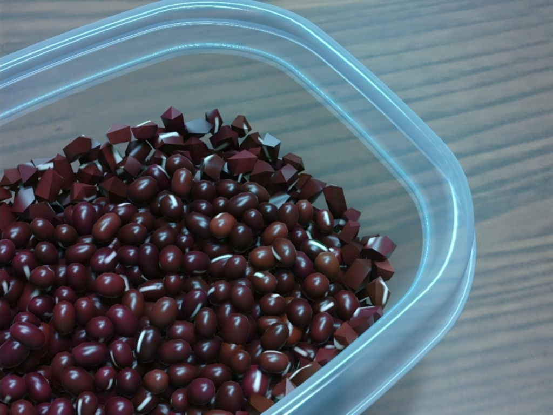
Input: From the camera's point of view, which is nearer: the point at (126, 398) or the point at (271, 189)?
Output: the point at (126, 398)
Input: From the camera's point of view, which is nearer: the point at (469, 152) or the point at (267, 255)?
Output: the point at (267, 255)
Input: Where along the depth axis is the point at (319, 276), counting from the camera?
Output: ~22.3 cm
